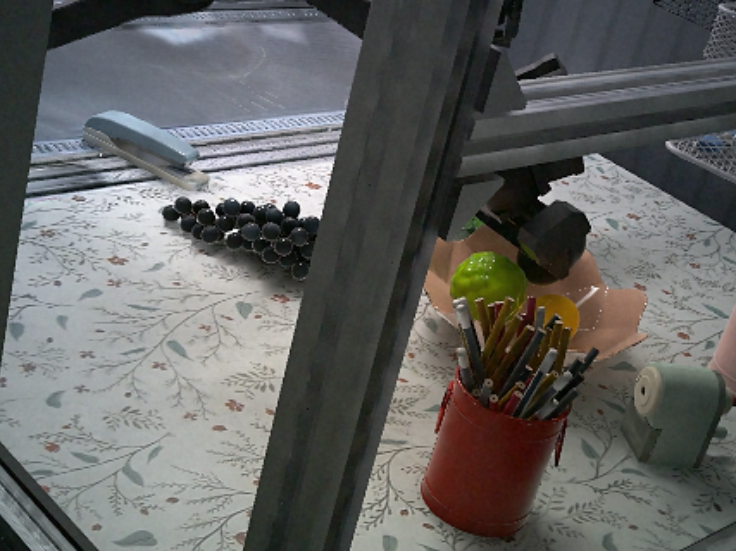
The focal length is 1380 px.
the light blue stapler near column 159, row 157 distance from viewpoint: 157 centimetres.
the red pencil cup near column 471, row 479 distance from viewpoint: 109 centimetres.
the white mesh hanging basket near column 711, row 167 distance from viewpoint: 95 centimetres.
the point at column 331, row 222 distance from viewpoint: 62 centimetres.
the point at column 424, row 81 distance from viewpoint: 59 centimetres.
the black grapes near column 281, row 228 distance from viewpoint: 140 centimetres.
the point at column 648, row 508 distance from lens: 120 centimetres.
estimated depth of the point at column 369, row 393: 67 centimetres.
